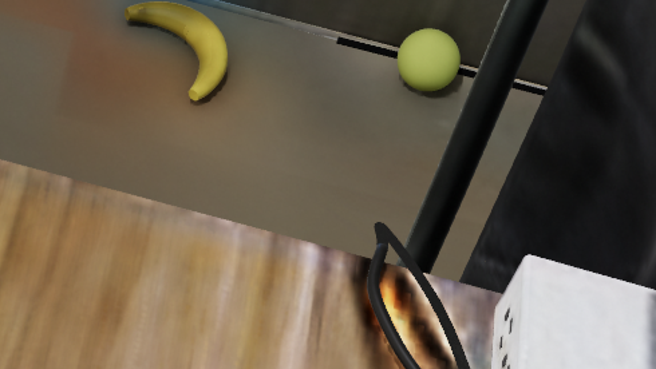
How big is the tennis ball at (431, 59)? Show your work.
Physical size ≈ 6.5 cm
Endpoints: (397, 59), (460, 59)
Size in the image = 460 − 397 = 63 px
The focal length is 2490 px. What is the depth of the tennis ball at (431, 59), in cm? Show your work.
Depth = focal length × physical size ÷ size in the image = 2490 × 6.5 ÷ 63 = 256.9 cm
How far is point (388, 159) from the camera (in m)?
2.57
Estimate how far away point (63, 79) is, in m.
2.55
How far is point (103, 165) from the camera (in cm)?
248.7
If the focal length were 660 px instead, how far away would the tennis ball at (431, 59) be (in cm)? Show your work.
Depth = focal length × physical size ÷ size in the image = 660 × 6.5 ÷ 63 = 68.1 cm
